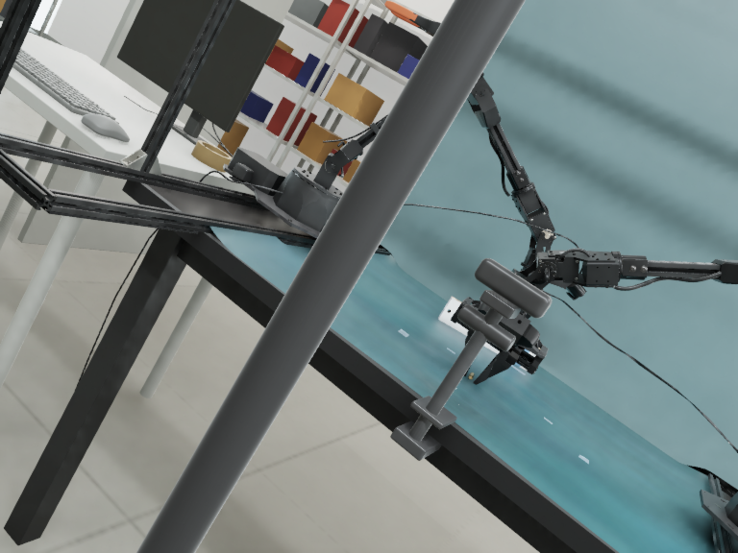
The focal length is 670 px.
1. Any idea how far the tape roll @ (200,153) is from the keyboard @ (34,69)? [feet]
1.3 ft or so.
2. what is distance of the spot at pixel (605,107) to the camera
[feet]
The camera is 4.9 ft from the spot at pixel (605,107).
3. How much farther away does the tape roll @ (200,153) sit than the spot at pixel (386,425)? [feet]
Approximately 2.1 ft.
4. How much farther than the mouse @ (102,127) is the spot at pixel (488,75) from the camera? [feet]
1.0 ft.
